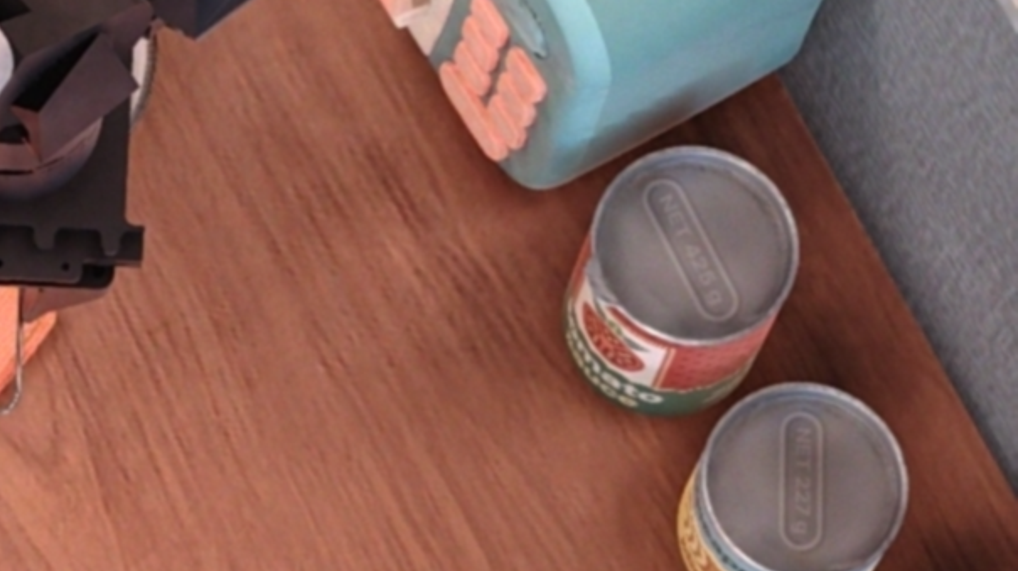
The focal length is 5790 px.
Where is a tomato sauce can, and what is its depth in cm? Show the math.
Location: (676, 253)
Opposite edges: (587, 235), (770, 327)
Apparent span = √((770 − 587)² + (327 − 235)²) = 205 px
True span ≈ 6.4 cm
Depth = focal length × true span / apparent span = 5790 × 6.4 / 205 = 180.8 cm
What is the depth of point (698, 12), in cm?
178.6
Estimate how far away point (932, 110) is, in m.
1.819
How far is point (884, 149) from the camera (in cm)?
188.1
